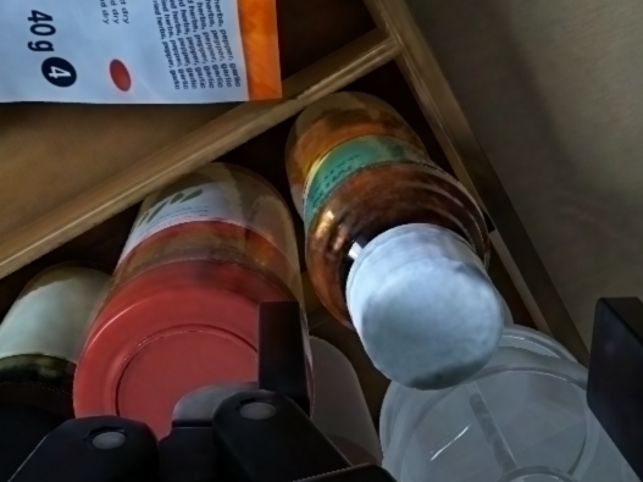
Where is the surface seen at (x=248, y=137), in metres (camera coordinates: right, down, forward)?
(-0.022, -0.030, 0.274)

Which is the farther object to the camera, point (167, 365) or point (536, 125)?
point (536, 125)

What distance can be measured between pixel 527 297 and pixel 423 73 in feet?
0.288

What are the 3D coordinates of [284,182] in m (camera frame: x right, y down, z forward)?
(-0.013, -0.020, 0.320)

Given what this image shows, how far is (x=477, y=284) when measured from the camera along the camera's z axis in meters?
0.177

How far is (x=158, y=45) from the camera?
248 mm

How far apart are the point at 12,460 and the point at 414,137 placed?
0.453 ft

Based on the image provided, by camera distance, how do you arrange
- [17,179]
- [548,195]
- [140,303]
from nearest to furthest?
[140,303]
[17,179]
[548,195]

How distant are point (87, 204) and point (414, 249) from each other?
14.2 centimetres

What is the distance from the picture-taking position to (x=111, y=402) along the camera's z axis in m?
0.210

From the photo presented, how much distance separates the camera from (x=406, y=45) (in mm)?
265

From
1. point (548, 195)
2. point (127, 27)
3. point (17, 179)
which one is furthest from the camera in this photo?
point (548, 195)

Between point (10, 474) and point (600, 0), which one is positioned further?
point (600, 0)

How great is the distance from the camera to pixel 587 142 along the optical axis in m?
0.333

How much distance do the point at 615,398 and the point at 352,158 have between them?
9.7cm

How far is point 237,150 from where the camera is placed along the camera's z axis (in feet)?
1.034

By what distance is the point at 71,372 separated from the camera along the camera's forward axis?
0.242 m

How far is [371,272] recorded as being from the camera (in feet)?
0.601

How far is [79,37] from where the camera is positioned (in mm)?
244

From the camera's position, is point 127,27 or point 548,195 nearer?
point 127,27

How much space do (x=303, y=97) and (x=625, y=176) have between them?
133mm

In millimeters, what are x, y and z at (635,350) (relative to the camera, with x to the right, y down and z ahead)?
(49, 17, 150)
